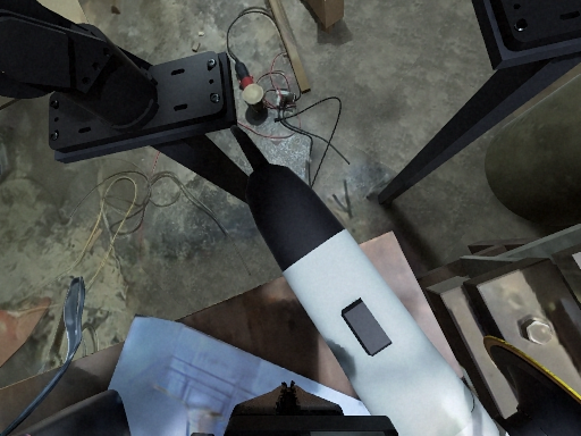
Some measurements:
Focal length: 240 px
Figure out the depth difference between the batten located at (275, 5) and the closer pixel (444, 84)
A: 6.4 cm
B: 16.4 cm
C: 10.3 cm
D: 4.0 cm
B
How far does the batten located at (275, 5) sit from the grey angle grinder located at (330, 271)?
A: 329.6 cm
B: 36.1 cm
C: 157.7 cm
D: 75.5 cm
C
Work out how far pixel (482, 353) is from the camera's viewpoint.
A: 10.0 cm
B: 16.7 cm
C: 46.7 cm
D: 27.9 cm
D
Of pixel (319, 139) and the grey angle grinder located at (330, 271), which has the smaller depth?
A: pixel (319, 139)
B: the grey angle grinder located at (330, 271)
B
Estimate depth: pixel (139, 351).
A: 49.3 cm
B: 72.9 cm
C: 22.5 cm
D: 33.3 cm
C
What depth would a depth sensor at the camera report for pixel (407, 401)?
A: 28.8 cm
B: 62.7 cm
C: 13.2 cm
C
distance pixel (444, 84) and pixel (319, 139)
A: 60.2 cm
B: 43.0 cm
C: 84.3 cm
A
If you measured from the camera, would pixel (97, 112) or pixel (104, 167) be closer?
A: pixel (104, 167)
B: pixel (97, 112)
B
